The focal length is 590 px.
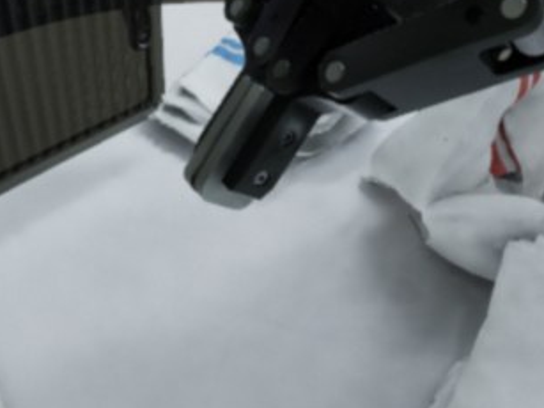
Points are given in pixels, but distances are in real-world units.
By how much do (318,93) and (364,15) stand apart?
0.079ft

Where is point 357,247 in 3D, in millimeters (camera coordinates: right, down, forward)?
(59, 30, 406)

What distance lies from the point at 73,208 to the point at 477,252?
282mm

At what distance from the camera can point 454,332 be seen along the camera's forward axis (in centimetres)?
35.7

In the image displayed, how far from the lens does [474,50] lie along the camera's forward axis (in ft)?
0.40

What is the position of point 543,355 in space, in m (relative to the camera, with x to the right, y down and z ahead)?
(0.150, 0.084, 0.295)

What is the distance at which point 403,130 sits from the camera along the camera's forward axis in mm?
359

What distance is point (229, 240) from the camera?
15.85 inches

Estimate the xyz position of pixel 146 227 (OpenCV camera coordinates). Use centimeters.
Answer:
(-8.8, 1.7, 40.5)

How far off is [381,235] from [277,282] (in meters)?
0.09

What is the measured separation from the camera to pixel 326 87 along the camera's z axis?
0.14m

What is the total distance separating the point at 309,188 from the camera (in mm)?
447

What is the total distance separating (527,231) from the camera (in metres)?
0.35

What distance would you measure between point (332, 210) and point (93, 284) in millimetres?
179

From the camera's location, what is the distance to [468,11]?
0.12 metres

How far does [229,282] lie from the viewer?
0.38 m
